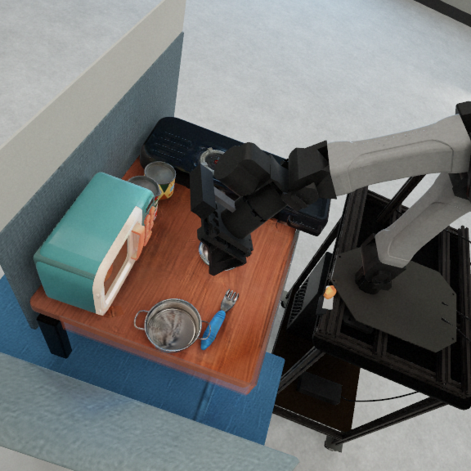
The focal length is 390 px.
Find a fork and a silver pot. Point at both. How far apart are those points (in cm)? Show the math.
Fork: pixel (214, 326), depth: about 73.4 cm
Silver pot: pixel (172, 331), depth: about 72.2 cm
Offset across the image: about 7.5 cm
Depth offset = 73.4 - 72.2 = 1.2 cm
Straight-line distance = sqrt(offset across the image^2 + depth offset^2) = sqrt(7.5^2 + 1.2^2) = 7.6 cm
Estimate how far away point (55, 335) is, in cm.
72.8
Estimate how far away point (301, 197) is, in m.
0.561
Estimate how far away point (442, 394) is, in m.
0.799
